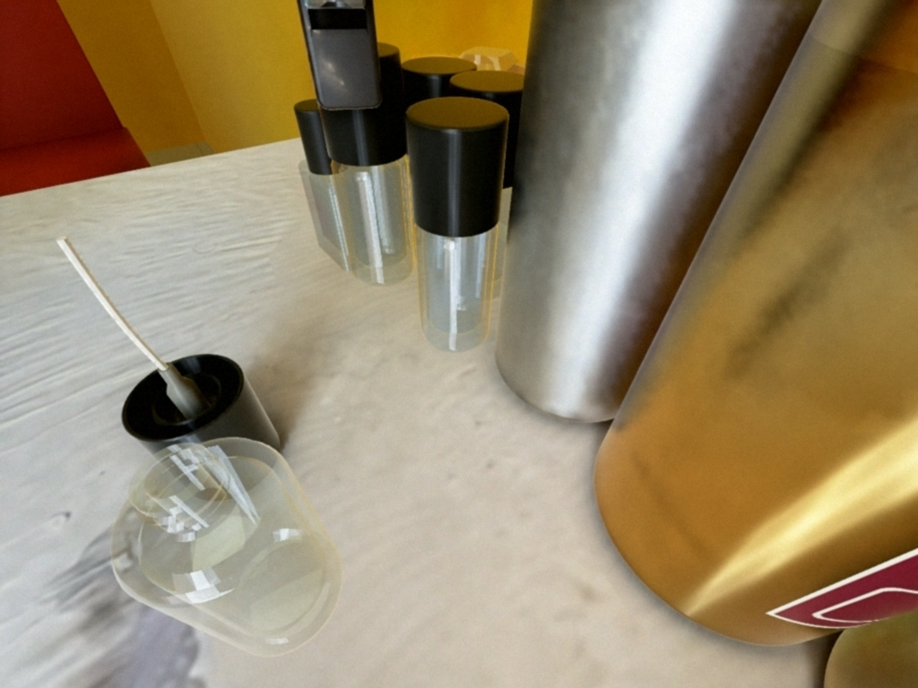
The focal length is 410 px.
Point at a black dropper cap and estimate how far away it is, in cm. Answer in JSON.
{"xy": [215, 392], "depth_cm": 13.2}
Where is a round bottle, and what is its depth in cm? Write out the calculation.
Pixel: (370, 229)
Endpoints: (342, 224), (411, 219)
Apparent span = sqrt((411 - 342)^2 + (224 - 219)^2) = 69 px
Real span ≈ 3.1 cm
Depth = focal length * real span / apparent span = 410 * 3.1 / 69 = 18.4 cm
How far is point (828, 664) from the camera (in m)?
0.10
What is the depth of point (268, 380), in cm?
17.1
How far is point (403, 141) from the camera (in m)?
0.16
